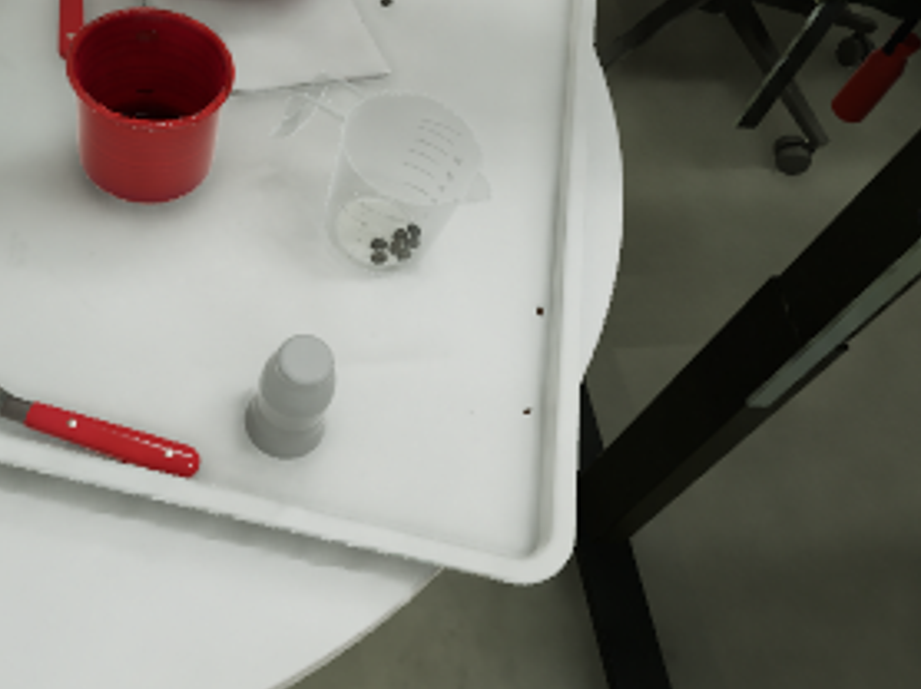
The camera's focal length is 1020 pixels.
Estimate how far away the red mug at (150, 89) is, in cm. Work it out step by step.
True size ≈ 11.3 cm
Endpoints: (150, 6), (150, 204)
Apparent size = 204 - 6 = 198 px
Depth = focal length × true size / apparent size = 1020 × 11.3 / 198 = 58.2 cm
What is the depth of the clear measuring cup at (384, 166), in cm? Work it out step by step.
True size ≈ 11.6 cm
Endpoints: (311, 82), (441, 231)
Apparent size = √((441 - 311)² + (231 - 82)²) = 198 px
Depth = focal length × true size / apparent size = 1020 × 11.6 / 198 = 59.8 cm
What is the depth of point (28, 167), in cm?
59.7
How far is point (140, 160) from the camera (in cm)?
56.2
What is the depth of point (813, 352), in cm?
75.2
